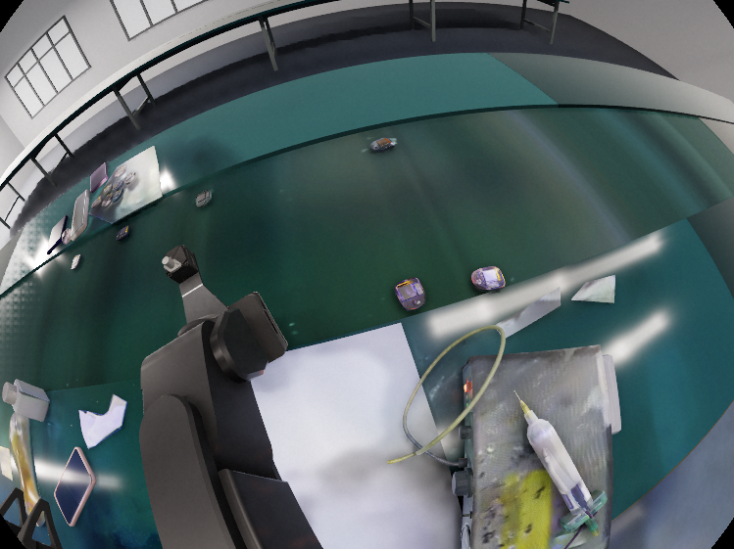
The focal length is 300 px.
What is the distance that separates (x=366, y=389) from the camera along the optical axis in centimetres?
32.1

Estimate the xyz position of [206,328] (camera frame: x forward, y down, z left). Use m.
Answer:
(0.177, 0.035, 0.105)

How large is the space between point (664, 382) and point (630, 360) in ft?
0.255

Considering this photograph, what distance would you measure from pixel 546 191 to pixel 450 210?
187 millimetres

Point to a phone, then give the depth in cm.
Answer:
[78,455], 27.4 cm

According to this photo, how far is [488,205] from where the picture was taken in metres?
0.438

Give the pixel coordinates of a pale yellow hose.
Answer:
(426, 373)

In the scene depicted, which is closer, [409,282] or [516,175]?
[409,282]

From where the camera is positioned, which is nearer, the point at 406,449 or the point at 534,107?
the point at 406,449

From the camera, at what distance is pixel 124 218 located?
0.555m

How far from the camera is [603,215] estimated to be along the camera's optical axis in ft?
1.333

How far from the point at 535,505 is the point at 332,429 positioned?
224 mm

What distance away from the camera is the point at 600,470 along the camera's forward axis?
187 mm

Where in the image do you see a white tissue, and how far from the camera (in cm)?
[90, 428], 30.4 cm

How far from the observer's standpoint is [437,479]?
0.261 metres

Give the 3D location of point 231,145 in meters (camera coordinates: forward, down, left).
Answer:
(0.598, -0.293, 0.307)

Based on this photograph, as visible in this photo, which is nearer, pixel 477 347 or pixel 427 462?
pixel 427 462

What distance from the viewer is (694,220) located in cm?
37.1

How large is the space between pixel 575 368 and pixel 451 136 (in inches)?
18.49

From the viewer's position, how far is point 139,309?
41.8 centimetres

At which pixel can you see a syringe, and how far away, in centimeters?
[543,439], 19.9 centimeters
